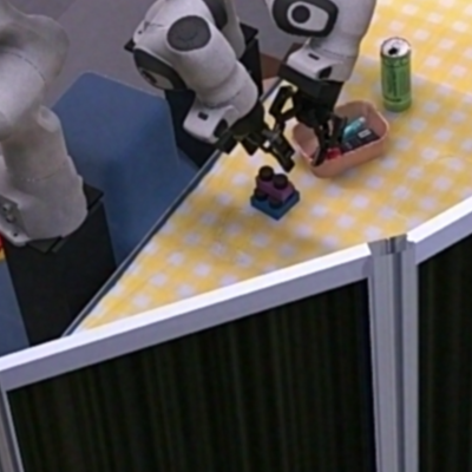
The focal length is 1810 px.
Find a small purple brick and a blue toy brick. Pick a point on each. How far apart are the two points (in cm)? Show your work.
Small purple brick: at (277, 190), depth ≈ 318.1 cm
Blue toy brick: at (276, 211), depth ≈ 319.9 cm
Gap across the image ≈ 3.7 cm
Depth gap = 319.9 − 318.1 = 1.8 cm
Distance = √(gap across the image² + depth gap²) = √(3.7² + 1.8²) = 4.1 cm
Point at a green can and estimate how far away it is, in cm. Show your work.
Location: (392, 99)
Opposite edges: (395, 36), (397, 113)
Size in pixels = √((397 − 395)² + (113 − 36)²) = 77 px
Real size ≈ 14.8 cm
Depth = focal length × real size ÷ size in pixels = 1810 × 14.8 ÷ 77 = 347.9 cm
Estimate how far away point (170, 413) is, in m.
1.959
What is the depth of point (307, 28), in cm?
305.0
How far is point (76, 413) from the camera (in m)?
1.906
